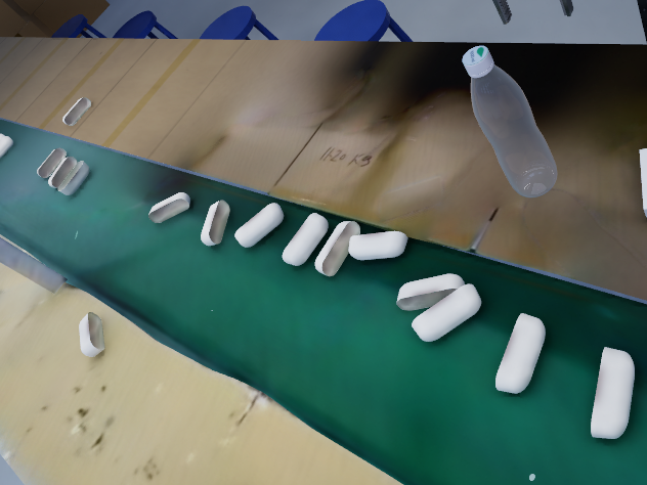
What's farther from the viewpoint: the clear bottle @ (497,104) or point (84,285)? Answer in a sentence.
That's point (84,285).
What's the distance to point (435,238) from the camera position? Tell me briefly.
39.4 inches or so.
Along the camera's optical axis, how much farther is point (181,41) than point (548,80)? Tell me briefly.
By about 40.1 inches.
Checking: how far is point (379,250) from my camera right now? Tell me briefly.
Roughly 41.0 inches.
Is point (311,314) set back farther from the camera than point (523,39)? True or false?
False
